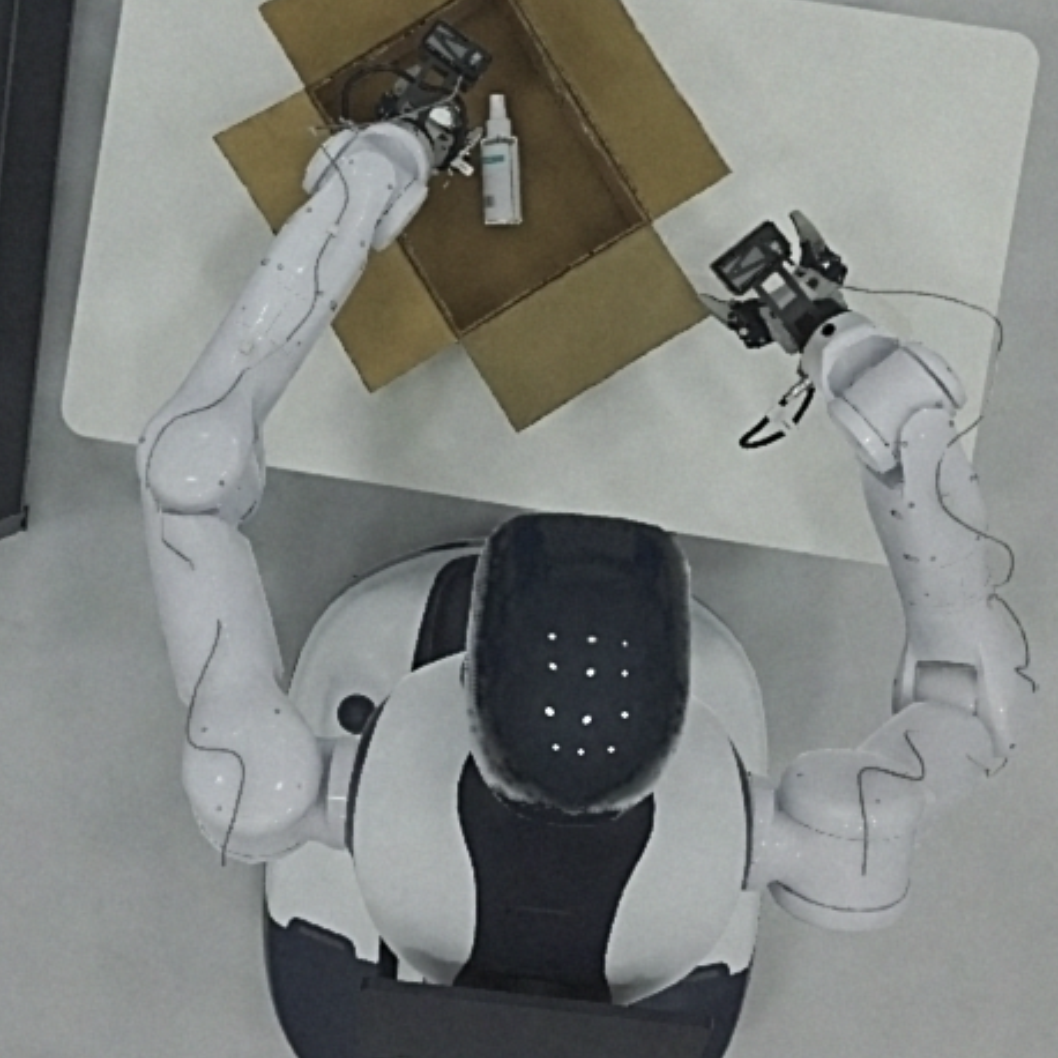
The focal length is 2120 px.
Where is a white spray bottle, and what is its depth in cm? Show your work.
Location: (500, 211)
Edge pixels: (497, 94), (503, 223)
Span in the image = √((503 − 497)² + (223 − 94)²) = 129 px
Real span ≈ 14.0 cm
Depth = focal length × real span ÷ span in the image = 2120 × 14.0 ÷ 129 = 230.1 cm
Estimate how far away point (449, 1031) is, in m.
1.697
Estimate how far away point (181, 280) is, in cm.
234.5
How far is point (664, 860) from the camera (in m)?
1.612
